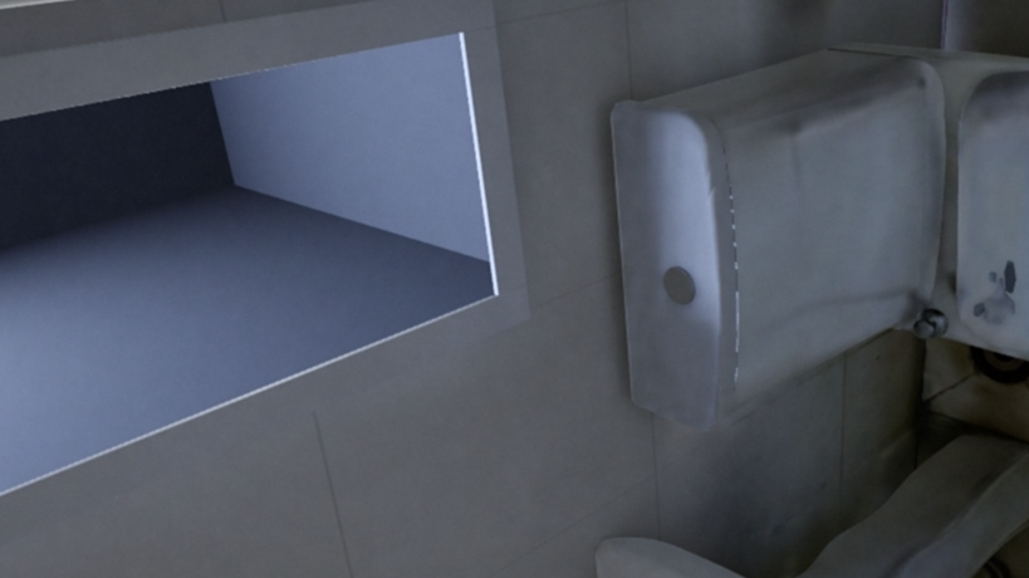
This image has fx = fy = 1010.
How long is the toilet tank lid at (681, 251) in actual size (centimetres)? 36.2
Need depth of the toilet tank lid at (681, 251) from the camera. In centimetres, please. 107.9
